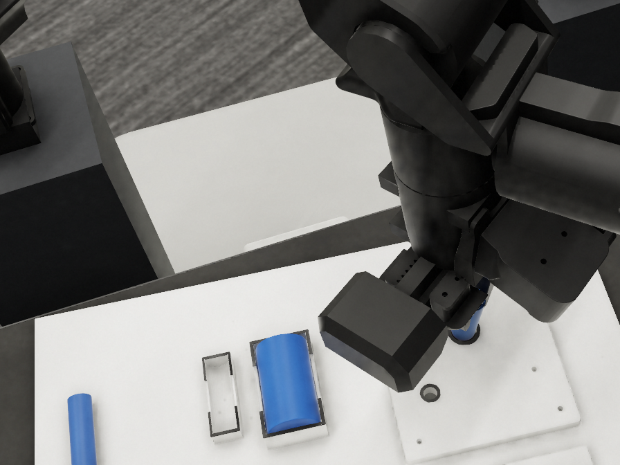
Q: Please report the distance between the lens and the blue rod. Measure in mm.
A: About 584 mm.
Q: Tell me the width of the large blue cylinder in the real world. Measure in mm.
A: About 32 mm.
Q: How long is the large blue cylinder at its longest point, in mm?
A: About 59 mm.
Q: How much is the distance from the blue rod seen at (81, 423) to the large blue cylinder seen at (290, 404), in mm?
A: About 133 mm.
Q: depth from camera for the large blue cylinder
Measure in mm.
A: About 569 mm.
